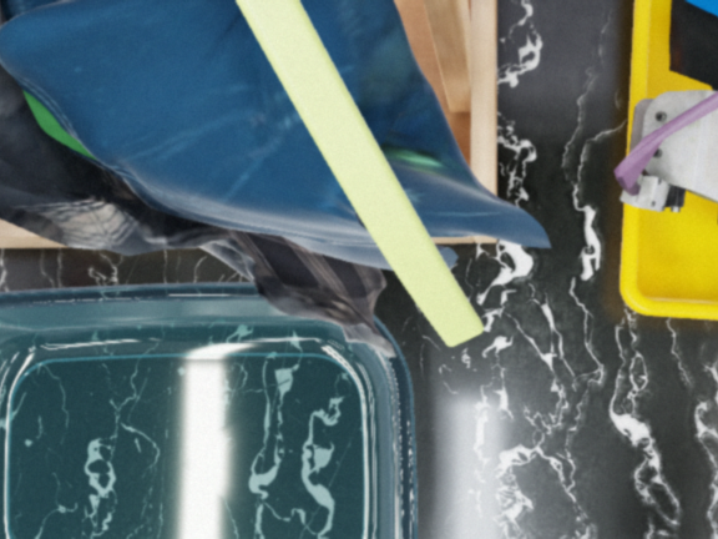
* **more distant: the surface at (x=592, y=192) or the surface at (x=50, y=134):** The surface at (x=592, y=192)
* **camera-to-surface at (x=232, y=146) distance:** 236 millimeters
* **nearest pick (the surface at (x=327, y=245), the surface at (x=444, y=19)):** The surface at (x=327, y=245)
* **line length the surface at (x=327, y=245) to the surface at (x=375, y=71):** 146 millimeters
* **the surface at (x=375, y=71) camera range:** 224 millimeters
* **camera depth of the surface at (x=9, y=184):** 222 millimeters
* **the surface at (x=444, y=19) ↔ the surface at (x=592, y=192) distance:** 209 millimeters
